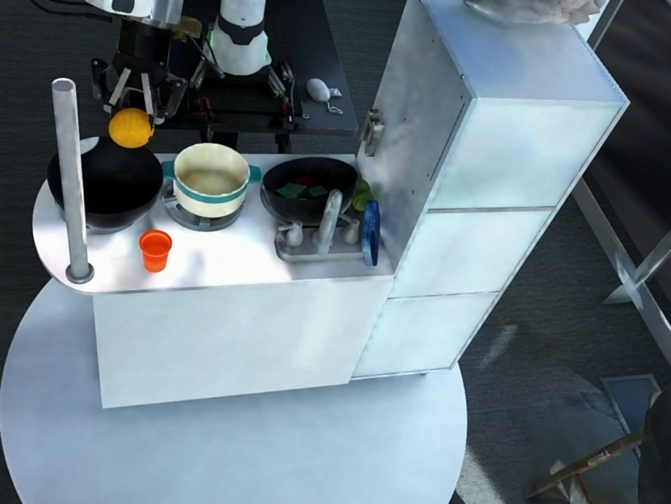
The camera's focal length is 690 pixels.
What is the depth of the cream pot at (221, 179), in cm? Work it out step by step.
Actual span ≈ 13.2 cm
Edge pixels: (176, 199), (244, 159)
Apparent span = √((244 - 176)² + (199 - 159)²) = 79 px
Distance = focal length · actual span / apparent span = 690 · 13.2 / 79 = 115.3 cm
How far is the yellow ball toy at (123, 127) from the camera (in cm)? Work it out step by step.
Actual span ≈ 6.2 cm
Edge pixels: (108, 127), (150, 127)
Apparent span = 150 - 108 = 42 px
Distance = focal length · actual span / apparent span = 690 · 6.2 / 42 = 101.9 cm
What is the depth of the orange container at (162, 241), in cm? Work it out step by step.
Actual span ≈ 6.6 cm
Edge pixels: (152, 229), (162, 270)
Apparent span = √((162 - 152)² + (270 - 229)²) = 42 px
Distance = focal length · actual span / apparent span = 690 · 6.6 / 42 = 108.4 cm
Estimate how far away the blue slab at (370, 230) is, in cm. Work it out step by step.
Actual span ≈ 12.0 cm
Edge pixels: (368, 266), (373, 199)
Apparent span = √((373 - 368)² + (266 - 199)²) = 67 px
Distance = focal length · actual span / apparent span = 690 · 12.0 / 67 = 123.6 cm
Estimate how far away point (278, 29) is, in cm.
208.8
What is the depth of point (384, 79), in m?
1.20
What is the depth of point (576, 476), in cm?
215.2
